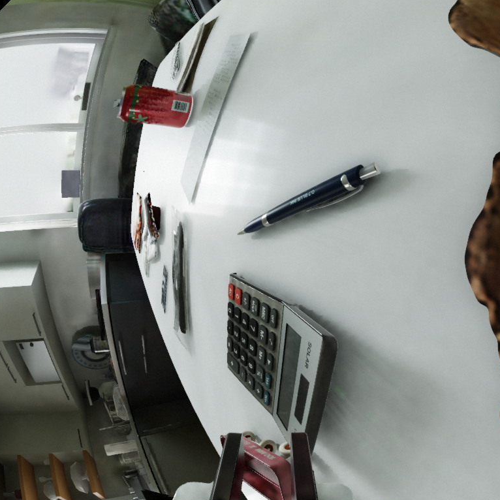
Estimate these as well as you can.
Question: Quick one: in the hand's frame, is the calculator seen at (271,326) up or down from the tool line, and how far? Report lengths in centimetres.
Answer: Move the gripper 2.4 centimetres up.

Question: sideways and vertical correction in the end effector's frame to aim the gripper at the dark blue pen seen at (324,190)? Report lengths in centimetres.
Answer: Move 3.2 centimetres right and 11.5 centimetres up.

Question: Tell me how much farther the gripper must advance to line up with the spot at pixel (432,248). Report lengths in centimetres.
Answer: Approximately 2.4 centimetres.

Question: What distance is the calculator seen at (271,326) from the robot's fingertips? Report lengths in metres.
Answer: 0.093 metres, roughly.

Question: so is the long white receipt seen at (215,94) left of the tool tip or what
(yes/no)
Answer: Yes.

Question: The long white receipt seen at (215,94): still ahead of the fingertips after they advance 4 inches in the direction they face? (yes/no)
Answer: Yes.

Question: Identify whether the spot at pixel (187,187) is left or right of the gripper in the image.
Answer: Going by the photo, left.

